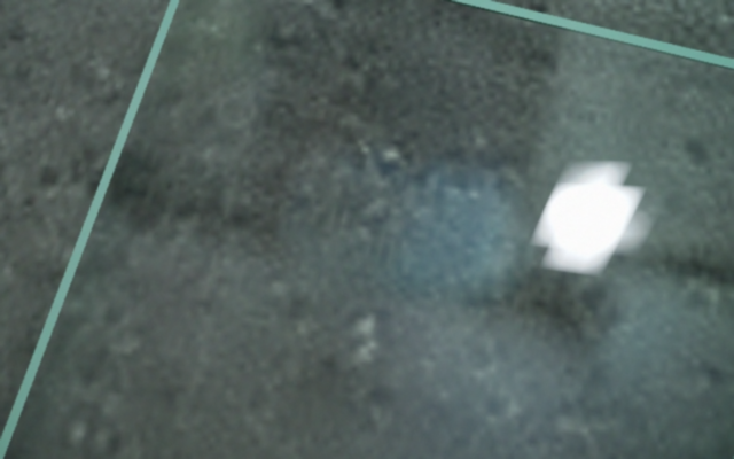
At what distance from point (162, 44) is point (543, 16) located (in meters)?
0.061

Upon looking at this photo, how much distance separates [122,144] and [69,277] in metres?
0.022

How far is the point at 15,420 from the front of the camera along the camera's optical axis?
0.399ft

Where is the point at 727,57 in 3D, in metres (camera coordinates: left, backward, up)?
(-0.056, -0.135, 0.027)

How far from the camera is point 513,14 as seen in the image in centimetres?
13.8

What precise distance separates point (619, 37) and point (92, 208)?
86 mm

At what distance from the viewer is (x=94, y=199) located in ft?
0.428

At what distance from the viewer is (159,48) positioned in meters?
0.137

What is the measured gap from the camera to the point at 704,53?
13.5 centimetres

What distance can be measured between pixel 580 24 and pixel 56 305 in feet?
0.299

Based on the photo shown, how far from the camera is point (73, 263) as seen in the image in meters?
0.128

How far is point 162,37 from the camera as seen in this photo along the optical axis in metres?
0.138

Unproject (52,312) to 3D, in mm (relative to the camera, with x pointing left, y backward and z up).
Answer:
(46, -126, -12)

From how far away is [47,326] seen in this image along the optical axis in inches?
4.93

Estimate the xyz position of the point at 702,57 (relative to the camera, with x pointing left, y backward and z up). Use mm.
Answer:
(-52, -135, 27)

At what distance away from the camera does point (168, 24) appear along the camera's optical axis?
138 millimetres
